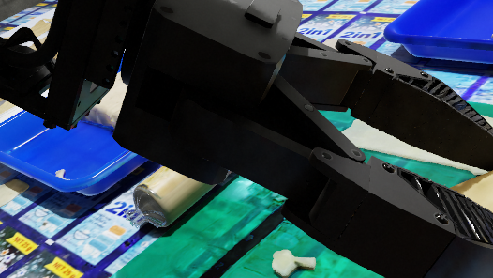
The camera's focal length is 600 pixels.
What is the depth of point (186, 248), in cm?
48.7
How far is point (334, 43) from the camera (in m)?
0.653
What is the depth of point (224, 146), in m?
0.199
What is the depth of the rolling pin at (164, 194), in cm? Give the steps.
Real span ≈ 4.2 cm
Edge pixels: (149, 176), (181, 214)
Span in the image = sqrt((181 - 149)^2 + (214 - 176)^2) = 50 px
Distance from the camera = focal length * real span / span in the image = 600 * 4.2 / 50 = 50.4 cm
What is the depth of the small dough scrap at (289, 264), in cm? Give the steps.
Real span ≈ 3.3 cm
Edge pixels: (271, 264), (315, 264)
Span in the image = 315 - 271 = 44 px
Distance from the camera = focal length * real span / span in the image = 600 * 3.3 / 44 = 45.0 cm
